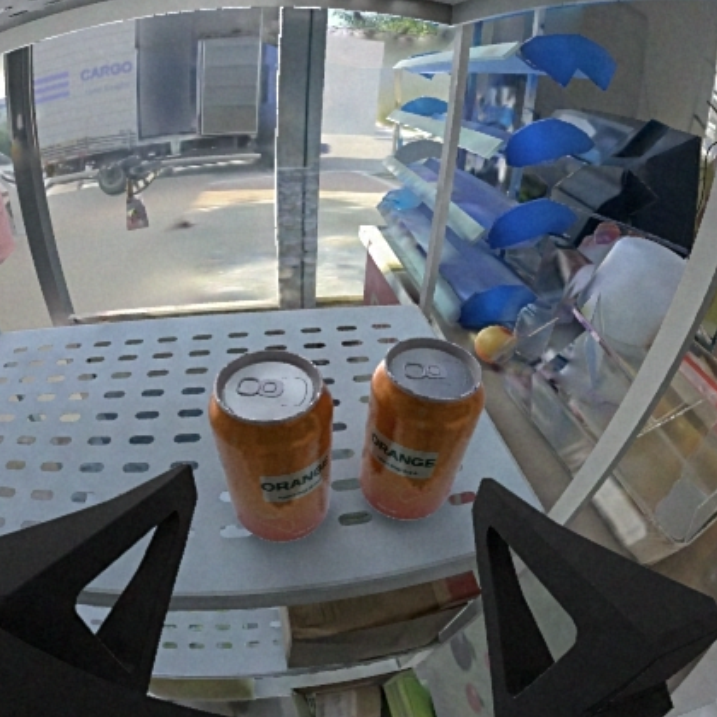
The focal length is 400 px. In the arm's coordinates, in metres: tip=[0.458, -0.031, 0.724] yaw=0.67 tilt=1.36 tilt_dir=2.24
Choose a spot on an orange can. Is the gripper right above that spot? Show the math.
Orange can: pixel (419, 388)
Going straight down, the gripper lands at: (323, 695)
Offset right in the image ≈ 0.038 m
Offset up in the image ≈ 0.087 m
Image right, in the arm's axes = (cos(yaw), sin(yaw)) = (cos(0.67), sin(0.67)) = (0.784, 0.621)
Image up, in the arm's axes = (-sin(yaw), cos(yaw)) = (-0.621, 0.784)
Move = offset right × image right + offset up × image up = 0.038 × (0.784, 0.621) + 0.087 × (-0.621, 0.784) = (-0.024, 0.092) m
Target = tip + move = (0.458, -0.031) + (-0.024, 0.092) = (0.434, 0.061) m
Distance to move = √((-0.024)² + 0.092²) = 0.095 m
Lined up (within 0.02 m)? 0.095 ≥ 0.02, so no
